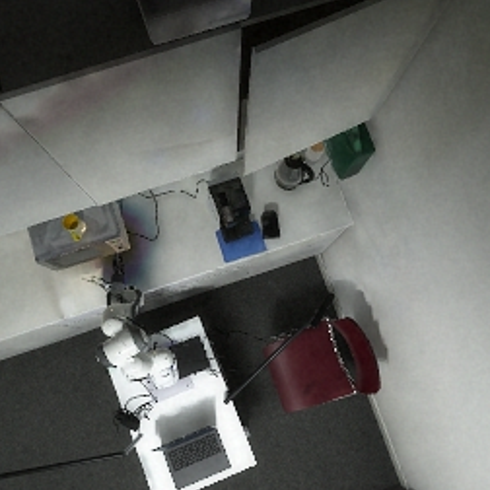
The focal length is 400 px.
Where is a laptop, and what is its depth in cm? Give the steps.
Location: (193, 454)
Endpoints: (169, 468), (223, 445)
Size in pixels = sqrt((223 - 169)^2 + (468 - 445)^2) = 59 px
Actual size: about 32.5 cm
Depth = focal length * actual size / size in pixels = 400 * 32.5 / 59 = 220.3 cm
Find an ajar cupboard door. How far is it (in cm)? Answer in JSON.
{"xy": [337, 86], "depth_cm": 129.8}
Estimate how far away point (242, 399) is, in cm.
302.2
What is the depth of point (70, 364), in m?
3.03
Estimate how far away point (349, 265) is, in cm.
260.4
